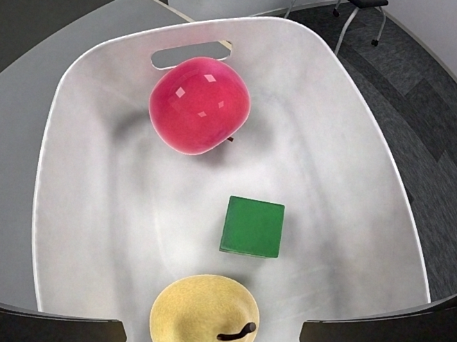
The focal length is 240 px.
Input: From the tips of the fingers, how far forward along the approach axis is the yellow pear at (208, 329)? Reply in plain English.
Output: I'd say 1.2 cm.
Input: From the tips of the fingers, how far forward along the approach axis is the green cube at (245, 217)? Reply in plain English.
Output: I'd say 8.2 cm.
Input: From the tips of the fingers, how far forward along the approach axis is the red apple at (212, 104)? Reply in plain English.
Output: I'd say 8.9 cm.
Input: From the tips of the fingers, how far forward along the approach axis is point (31, 295)? Reply in plain English.
Output: I'd say 7.7 cm.
Input: Which horizontal and vertical shift centers the end effector on the green cube at (245, 217)? Reply in plain English.
Output: Move 2.2 cm right and 2.3 cm up to align with the green cube at (245, 217).
Input: How far to the left or right of where the gripper is pointing is the yellow pear at (208, 329)? Reply in plain English.
Output: My estimate is 0.2 cm left.
